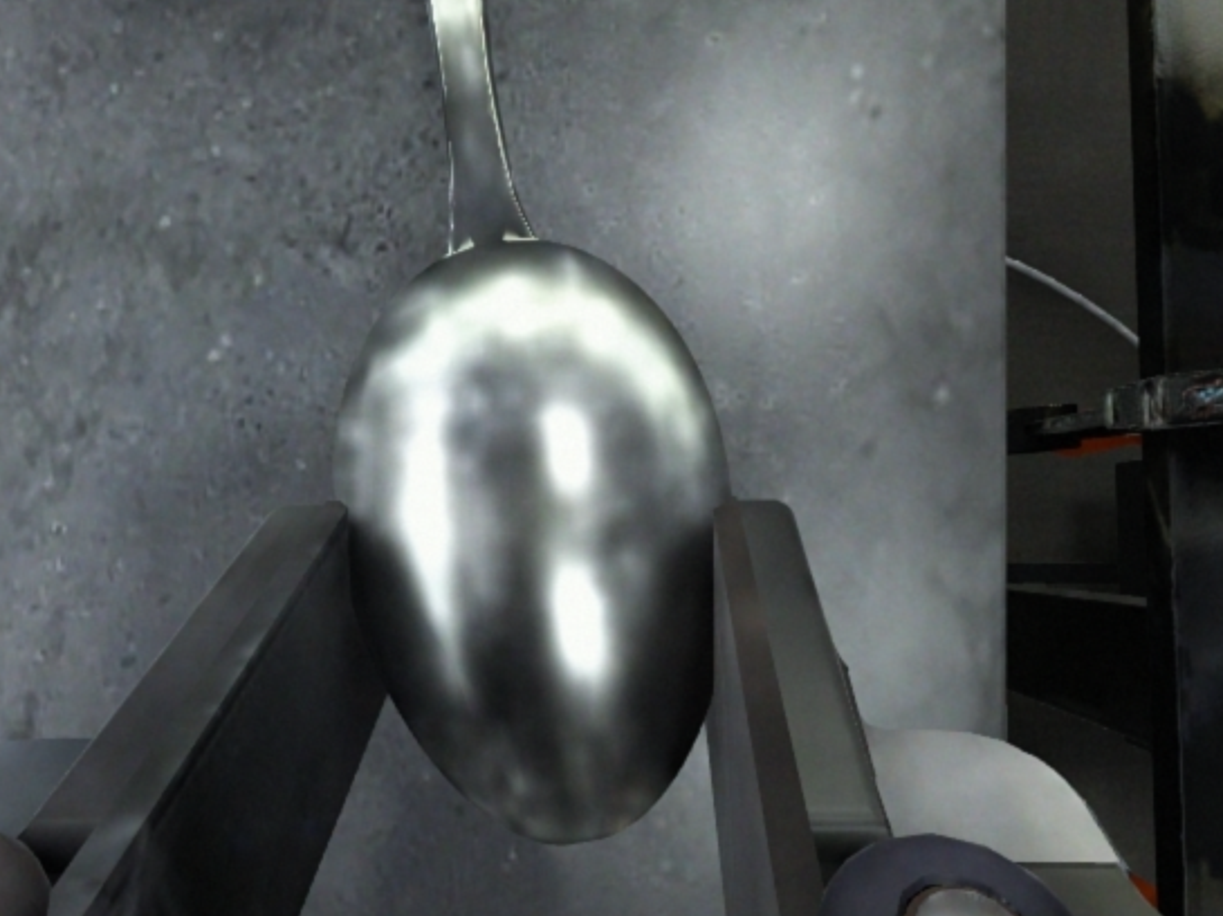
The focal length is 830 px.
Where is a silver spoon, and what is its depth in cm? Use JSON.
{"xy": [530, 432], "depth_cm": 6.7}
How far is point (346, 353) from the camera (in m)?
0.235
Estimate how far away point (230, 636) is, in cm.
5.7
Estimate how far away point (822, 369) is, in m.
0.237
